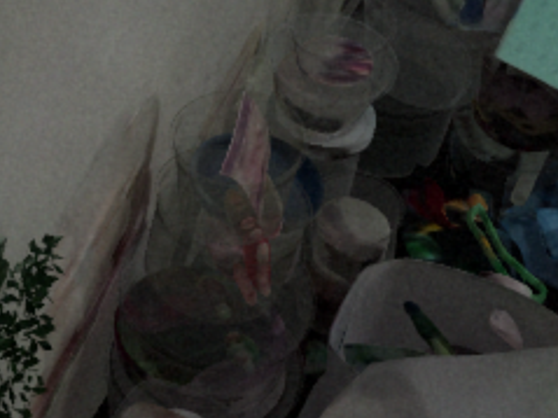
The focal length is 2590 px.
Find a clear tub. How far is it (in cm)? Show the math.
Pixel: (225, 283)
Endpoints: (149, 232), (294, 257)
Span in the image = √((294 - 149)² + (257 - 232)²) = 147 px
Actual span ≈ 10.8 cm
Distance = focal length · actual span / span in the image = 2590 · 10.8 / 147 = 190.3 cm
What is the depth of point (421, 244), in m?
2.18
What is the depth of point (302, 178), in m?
2.09
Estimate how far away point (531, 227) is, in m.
2.22
